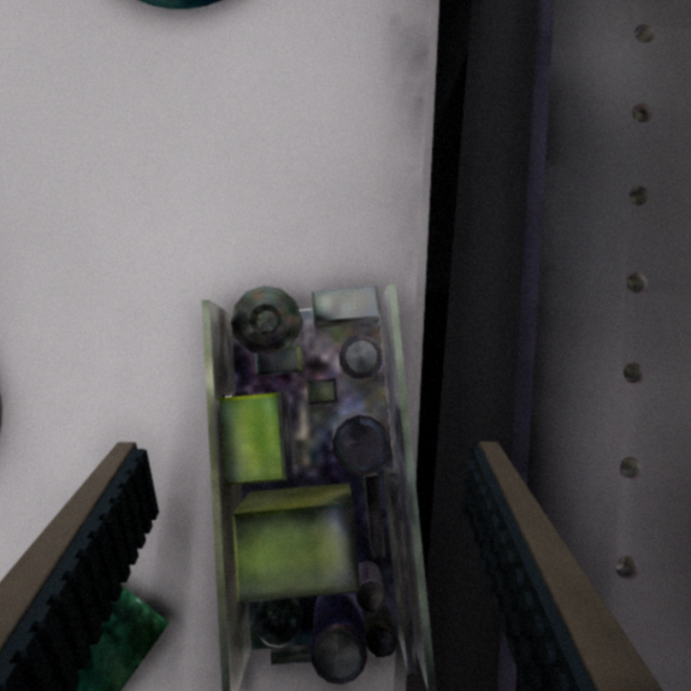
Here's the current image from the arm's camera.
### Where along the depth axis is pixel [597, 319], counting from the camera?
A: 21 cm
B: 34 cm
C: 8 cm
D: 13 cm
D

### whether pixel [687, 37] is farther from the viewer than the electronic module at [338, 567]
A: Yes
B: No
A

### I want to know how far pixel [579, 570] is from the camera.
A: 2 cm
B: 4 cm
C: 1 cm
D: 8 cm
D

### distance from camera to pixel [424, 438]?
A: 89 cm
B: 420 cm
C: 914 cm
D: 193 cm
A

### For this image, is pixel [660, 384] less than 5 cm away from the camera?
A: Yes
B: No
B

